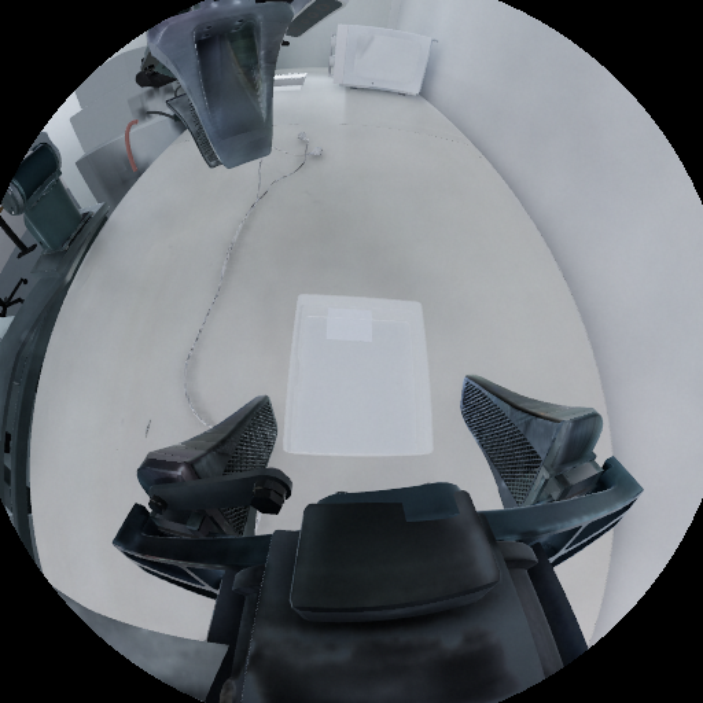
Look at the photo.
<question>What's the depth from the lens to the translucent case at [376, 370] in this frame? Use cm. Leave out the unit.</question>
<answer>16.5</answer>
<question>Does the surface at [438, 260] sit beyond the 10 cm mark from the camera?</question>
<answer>yes</answer>
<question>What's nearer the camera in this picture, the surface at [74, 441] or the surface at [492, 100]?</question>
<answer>surface at [74, 441]</answer>
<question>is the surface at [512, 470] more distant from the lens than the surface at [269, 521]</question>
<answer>no</answer>
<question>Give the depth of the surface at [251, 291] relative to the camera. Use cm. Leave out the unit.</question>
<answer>21.9</answer>
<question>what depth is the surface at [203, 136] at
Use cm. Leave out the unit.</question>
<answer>12.4</answer>
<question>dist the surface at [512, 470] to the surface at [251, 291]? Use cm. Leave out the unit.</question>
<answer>22.7</answer>
